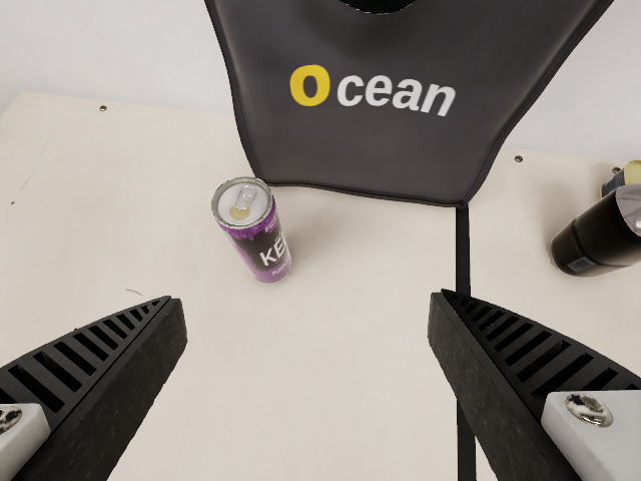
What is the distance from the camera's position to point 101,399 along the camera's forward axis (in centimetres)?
7.6

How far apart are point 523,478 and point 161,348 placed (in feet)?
0.344

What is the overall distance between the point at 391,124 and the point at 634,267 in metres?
0.374

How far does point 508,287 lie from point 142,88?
0.625 meters

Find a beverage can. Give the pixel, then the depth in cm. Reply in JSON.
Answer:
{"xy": [250, 220], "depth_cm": 27.4}

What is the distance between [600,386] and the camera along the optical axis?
0.267 feet

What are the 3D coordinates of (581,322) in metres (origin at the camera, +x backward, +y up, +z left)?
(-0.376, -0.098, -0.312)

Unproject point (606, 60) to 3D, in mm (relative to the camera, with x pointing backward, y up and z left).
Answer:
(-357, 204, -325)

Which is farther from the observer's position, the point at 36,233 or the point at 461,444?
the point at 36,233

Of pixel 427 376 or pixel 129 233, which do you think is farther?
pixel 129 233

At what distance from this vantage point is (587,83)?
383mm

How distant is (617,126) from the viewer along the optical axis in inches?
16.84

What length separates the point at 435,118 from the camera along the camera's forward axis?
0.301m

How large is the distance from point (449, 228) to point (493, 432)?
38.6 cm

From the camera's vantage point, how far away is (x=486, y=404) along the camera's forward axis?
0.080 m

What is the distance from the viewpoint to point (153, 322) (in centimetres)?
10.6

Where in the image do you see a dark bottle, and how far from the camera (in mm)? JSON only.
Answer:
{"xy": [608, 219], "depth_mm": 320}

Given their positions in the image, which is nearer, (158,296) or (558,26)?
(558,26)

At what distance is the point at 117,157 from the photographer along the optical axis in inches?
19.70
